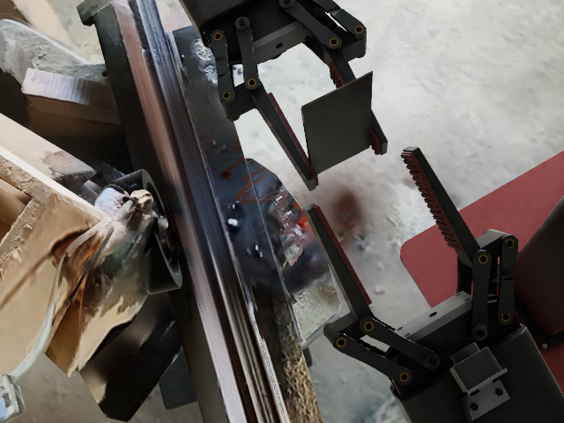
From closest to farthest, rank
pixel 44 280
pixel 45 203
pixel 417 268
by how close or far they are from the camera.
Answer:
pixel 45 203 → pixel 44 280 → pixel 417 268

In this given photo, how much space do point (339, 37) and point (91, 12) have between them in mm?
299

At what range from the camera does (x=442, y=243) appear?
1.77 m

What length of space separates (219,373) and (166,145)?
0.680 feet

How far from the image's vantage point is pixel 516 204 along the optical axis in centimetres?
178.1

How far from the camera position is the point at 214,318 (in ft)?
2.31

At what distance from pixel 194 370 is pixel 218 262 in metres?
0.10

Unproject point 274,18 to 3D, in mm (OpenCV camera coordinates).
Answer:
(-5, -137, 602)

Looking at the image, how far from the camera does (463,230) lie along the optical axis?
528 mm

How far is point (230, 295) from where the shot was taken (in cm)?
71.5

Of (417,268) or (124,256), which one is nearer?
(124,256)

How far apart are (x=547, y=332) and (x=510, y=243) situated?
47.52 inches

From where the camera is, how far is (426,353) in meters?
0.53

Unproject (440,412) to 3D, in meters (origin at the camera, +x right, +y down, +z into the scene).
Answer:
(0.098, 0.125, 0.527)

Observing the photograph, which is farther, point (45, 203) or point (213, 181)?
point (213, 181)

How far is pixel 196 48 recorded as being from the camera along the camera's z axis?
836 millimetres

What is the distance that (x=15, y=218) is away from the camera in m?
0.55

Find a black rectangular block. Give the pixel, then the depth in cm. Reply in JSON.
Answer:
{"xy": [346, 120], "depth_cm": 52.9}
